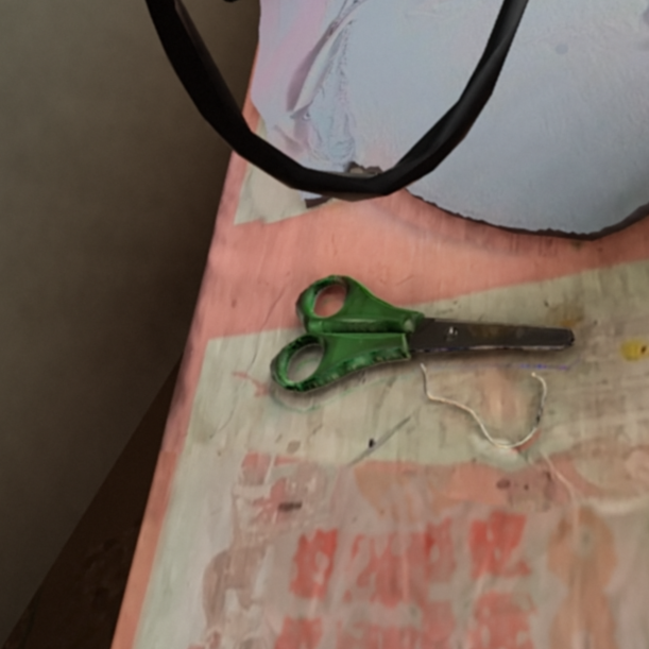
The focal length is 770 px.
Of the spot at pixel (625, 133) and the spot at pixel (519, 63), which lies nearer to the camera?
The spot at pixel (625, 133)
From the camera, how far is the green handled scissors at (396, 334), in cm? No need to be exact. Say it as you would aloud.
Thirty centimetres
From the green handled scissors at (396, 334), how far is the spot at pixel (513, 124), in cm? No need to be exact. Say it as you would aloud.
Ten centimetres
